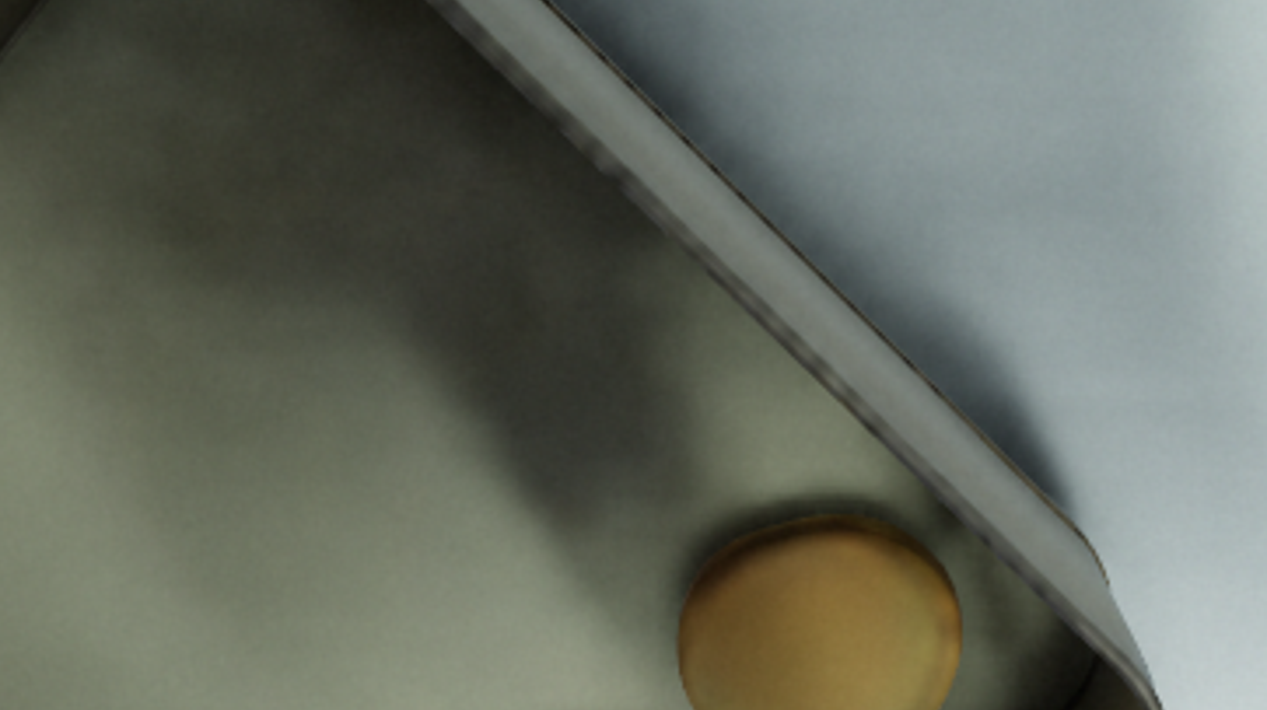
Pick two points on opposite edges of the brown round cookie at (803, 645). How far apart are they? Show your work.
Real span ≈ 4.4 cm
Edges: (675, 645), (961, 645)
Apparent span = 961 - 675 = 286 px
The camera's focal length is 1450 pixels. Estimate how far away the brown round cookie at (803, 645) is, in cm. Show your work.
Distance = focal length · real span / apparent span = 1450 · 4.4 / 286 = 22.3 cm
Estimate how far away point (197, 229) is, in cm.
21.2
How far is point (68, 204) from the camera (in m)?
0.211
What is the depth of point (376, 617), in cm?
23.1
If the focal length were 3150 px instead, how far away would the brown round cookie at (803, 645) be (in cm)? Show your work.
Distance = focal length · real span / apparent span = 3150 · 4.4 / 286 = 48.5 cm
